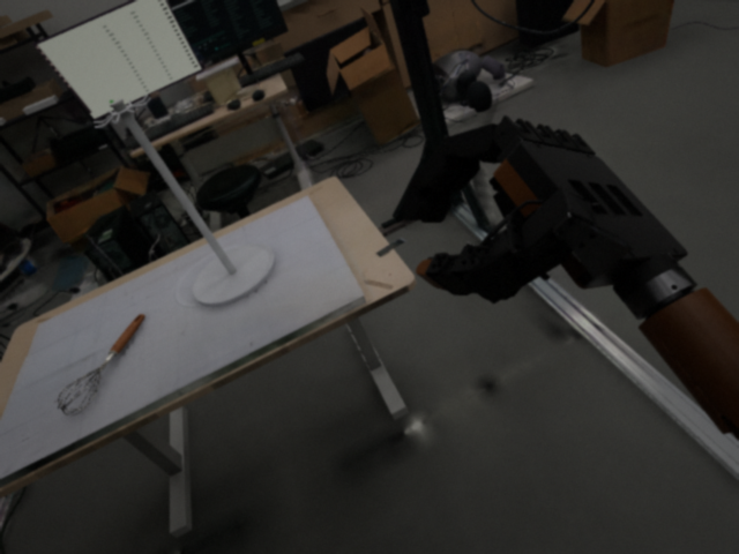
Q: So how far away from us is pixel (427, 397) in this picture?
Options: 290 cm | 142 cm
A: 142 cm
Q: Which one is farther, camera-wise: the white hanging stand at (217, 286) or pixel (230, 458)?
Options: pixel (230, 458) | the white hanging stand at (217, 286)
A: pixel (230, 458)
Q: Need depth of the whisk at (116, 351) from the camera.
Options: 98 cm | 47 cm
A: 98 cm
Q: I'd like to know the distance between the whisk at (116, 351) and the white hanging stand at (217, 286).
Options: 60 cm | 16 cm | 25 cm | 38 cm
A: 25 cm
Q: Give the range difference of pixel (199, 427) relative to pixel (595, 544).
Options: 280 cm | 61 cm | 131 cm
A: 61 cm
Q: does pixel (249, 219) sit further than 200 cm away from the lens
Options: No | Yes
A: No
